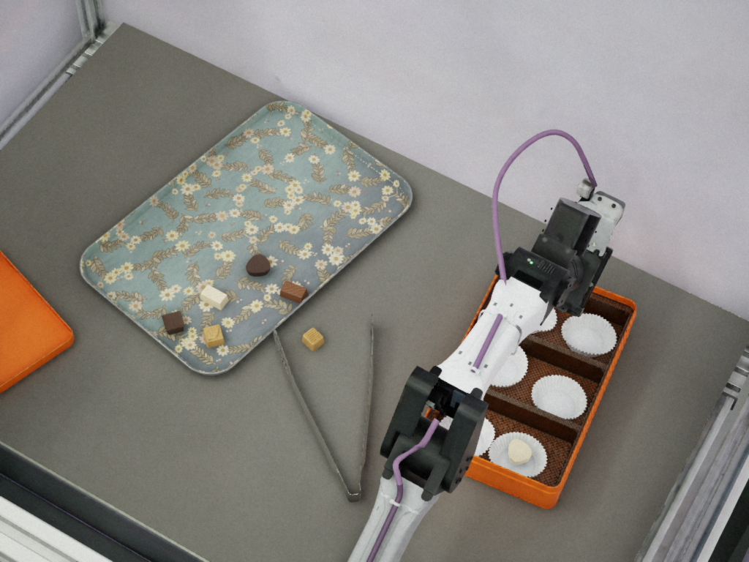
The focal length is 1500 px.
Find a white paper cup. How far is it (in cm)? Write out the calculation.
Location: (601, 339)
Edge pixels: (565, 342), (613, 327)
Apparent size = √((613 − 565)² + (342 − 327)²) = 50 px
Real size ≈ 7.0 cm
Depth = focal length × real size / apparent size = 1500 × 7.0 / 50 = 210.0 cm
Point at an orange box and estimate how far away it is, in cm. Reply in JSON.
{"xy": [493, 473], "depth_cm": 194.5}
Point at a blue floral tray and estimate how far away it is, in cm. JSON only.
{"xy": [293, 178], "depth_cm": 224.3}
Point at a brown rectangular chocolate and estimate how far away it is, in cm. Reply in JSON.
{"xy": [290, 292], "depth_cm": 211.2}
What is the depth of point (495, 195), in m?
1.79
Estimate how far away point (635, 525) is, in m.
1.95
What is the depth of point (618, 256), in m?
2.20
